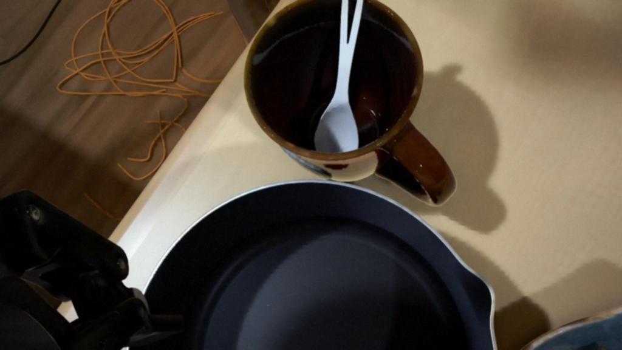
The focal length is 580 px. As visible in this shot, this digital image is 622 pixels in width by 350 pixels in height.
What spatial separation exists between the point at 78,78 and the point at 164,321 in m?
1.282

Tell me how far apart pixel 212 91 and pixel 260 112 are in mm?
1024

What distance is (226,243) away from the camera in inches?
15.63

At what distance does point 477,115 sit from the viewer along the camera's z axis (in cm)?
43.1

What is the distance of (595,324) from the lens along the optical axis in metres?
0.350

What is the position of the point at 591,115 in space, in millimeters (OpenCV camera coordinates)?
(205, -44, 420)

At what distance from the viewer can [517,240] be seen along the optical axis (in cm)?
40.3

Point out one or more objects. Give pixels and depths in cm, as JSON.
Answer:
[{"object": "spoon", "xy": [342, 121], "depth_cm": 40.3}]

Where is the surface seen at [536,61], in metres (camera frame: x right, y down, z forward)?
(0.171, -0.086, 0.437)

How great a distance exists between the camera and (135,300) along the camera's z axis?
0.710 ft

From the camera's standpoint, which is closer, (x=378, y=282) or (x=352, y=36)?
(x=352, y=36)

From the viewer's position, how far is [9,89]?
1.398 m

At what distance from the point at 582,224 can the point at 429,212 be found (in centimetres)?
10.4

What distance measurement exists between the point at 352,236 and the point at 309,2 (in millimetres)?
165

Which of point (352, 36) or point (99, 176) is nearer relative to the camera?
point (352, 36)

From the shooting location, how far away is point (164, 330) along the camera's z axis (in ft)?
0.772

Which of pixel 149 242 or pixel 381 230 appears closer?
pixel 381 230

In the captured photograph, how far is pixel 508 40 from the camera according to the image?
17.49 inches
